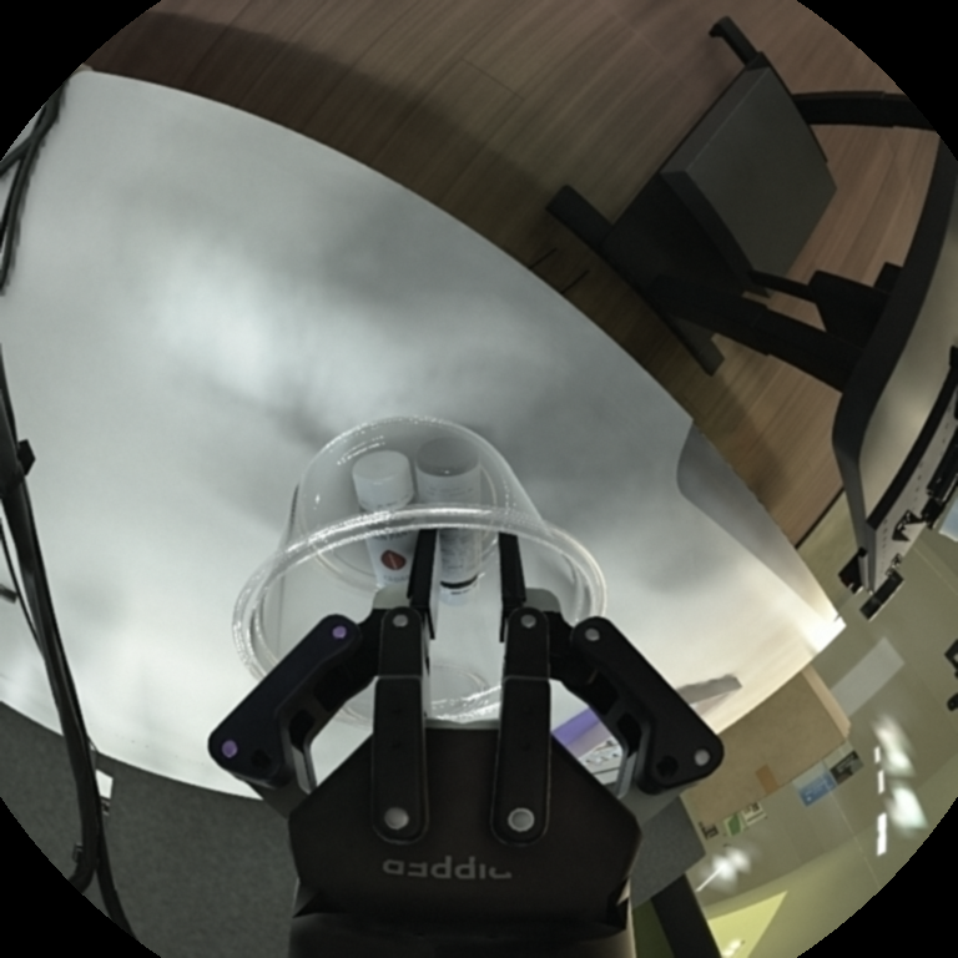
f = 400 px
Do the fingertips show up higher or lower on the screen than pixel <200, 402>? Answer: lower
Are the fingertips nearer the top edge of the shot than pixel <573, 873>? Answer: yes
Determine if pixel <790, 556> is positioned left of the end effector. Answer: no
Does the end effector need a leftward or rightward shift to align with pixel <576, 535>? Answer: right
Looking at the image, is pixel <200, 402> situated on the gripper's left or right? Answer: left
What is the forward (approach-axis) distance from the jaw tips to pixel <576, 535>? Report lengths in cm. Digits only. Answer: 4
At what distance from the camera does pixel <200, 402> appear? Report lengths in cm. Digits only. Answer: 12
